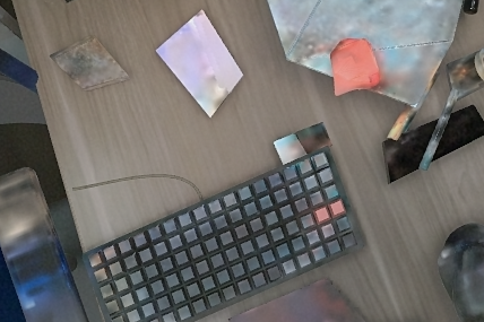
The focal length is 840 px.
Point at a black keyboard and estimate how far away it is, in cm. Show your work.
Position in the image: (174, 250)
Endpoints: (99, 304), (346, 195)
Apparent size = √((346 - 99)² + (304 - 195)²) = 270 px
Physical size ≈ 31.0 cm
Distance from the camera = focal length · physical size / apparent size = 840 · 31.0 / 270 = 96.4 cm
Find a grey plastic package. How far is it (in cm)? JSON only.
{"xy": [303, 0], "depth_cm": 99.1}
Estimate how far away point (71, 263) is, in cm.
124.9
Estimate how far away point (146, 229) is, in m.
0.977
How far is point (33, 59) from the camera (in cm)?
105.4
